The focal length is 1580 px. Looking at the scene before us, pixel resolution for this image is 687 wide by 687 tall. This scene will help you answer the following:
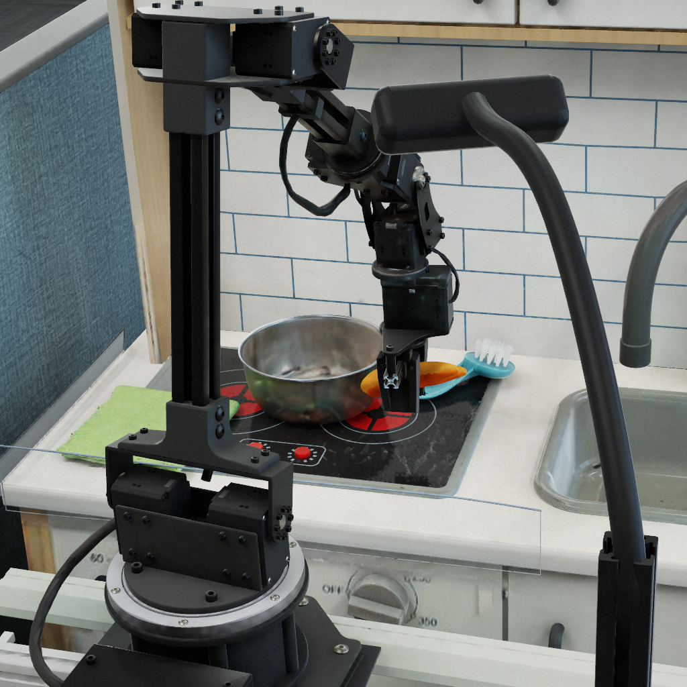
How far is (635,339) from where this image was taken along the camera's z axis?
43.73 inches

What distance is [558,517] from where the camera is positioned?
1.082 meters

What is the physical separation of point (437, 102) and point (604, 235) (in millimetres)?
546

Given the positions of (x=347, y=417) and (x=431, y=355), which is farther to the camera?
(x=431, y=355)

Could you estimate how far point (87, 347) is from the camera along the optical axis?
1470 mm

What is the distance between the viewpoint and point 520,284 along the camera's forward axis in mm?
1278

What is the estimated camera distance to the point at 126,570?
0.894m

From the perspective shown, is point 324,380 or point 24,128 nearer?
point 324,380

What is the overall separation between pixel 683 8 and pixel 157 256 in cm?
47.0

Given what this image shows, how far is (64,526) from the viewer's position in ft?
3.838

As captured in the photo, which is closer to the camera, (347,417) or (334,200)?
(334,200)

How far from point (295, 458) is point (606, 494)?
59.6cm

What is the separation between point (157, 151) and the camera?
1286 mm

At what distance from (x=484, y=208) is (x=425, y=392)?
15.4 centimetres

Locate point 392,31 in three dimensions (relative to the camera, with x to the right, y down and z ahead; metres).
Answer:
(0.036, -0.227, 1.149)

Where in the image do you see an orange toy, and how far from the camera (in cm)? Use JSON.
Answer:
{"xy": [440, 374], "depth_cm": 112.4}

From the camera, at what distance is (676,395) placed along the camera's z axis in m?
1.221

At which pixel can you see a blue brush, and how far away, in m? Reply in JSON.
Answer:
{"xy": [483, 359], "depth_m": 1.258}

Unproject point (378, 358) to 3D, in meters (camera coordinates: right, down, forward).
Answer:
(0.025, 0.011, 1.118)

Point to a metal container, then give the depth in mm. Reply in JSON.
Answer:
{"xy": [331, 355], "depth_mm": 1280}
